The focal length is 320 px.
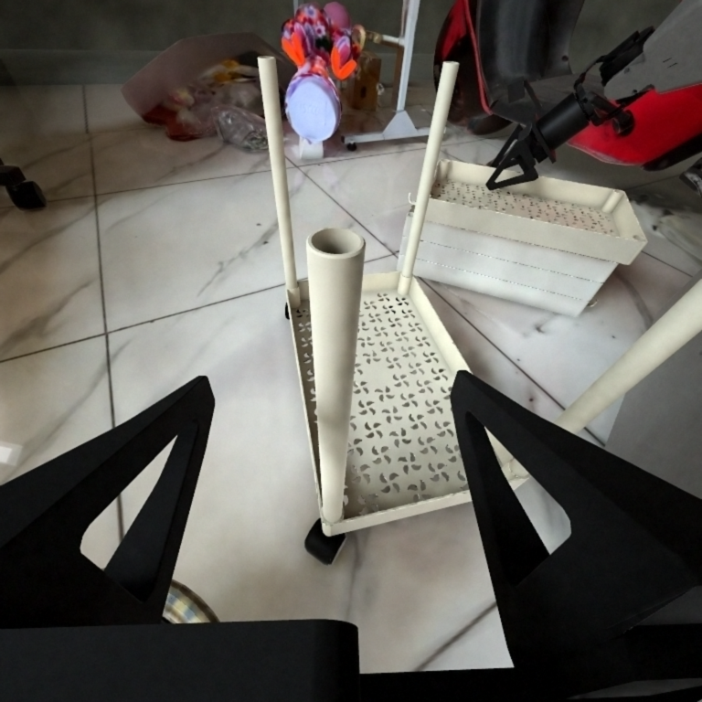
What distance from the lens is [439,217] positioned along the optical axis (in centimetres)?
51.1

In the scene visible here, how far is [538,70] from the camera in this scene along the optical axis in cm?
94.4

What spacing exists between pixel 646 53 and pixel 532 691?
2.136 ft

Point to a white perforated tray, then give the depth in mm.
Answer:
(600, 248), 459 mm

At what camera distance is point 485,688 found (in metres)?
0.067

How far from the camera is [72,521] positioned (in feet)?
0.192

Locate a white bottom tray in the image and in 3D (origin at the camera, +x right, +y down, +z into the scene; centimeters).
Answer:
(335, 314), at (-0.4, -1.0, 9.0)

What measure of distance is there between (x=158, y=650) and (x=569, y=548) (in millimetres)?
71

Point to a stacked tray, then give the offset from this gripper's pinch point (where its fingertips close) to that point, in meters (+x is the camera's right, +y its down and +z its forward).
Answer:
[545, 282], offset (0.321, -0.123, 0.403)

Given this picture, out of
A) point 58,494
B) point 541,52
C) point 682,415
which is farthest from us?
point 541,52

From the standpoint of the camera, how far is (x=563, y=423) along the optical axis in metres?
0.226

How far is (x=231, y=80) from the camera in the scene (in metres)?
1.072

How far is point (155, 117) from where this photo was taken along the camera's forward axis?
105.9 cm

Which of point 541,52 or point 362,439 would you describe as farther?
point 541,52

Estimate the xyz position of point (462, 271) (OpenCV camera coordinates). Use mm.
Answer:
(193, -139, 560)

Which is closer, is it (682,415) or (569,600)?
(569,600)

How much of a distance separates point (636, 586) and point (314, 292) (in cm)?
8.4

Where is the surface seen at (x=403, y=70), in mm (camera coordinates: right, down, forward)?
(155, -829, 952)

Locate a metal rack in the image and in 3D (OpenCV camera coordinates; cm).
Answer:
(401, 120), at (16.4, -74.8, 104.3)

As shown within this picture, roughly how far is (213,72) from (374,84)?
634 millimetres

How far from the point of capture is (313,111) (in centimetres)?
87.2
